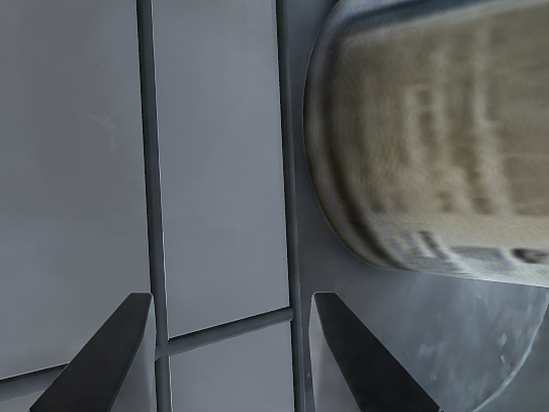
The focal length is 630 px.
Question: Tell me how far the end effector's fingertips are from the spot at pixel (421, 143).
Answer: 17.3 cm

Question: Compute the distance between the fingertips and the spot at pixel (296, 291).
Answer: 13.3 cm

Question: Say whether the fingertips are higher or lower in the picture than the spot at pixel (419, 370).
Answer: higher

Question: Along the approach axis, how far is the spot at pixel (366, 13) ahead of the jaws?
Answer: 21.3 cm

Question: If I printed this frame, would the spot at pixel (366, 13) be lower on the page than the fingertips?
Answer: no

